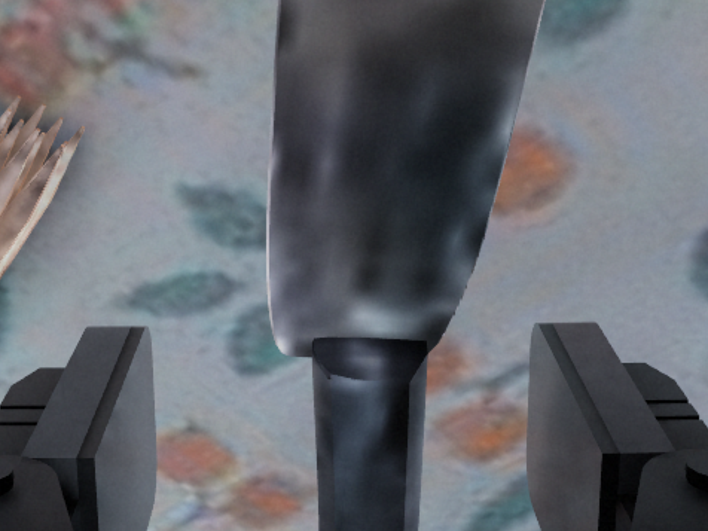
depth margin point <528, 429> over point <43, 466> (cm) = 4.4
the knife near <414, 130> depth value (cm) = 12.7
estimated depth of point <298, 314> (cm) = 14.3
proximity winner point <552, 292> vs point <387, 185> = point <387, 185>
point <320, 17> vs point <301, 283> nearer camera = point <320, 17>
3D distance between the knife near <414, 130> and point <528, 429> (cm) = 4.9
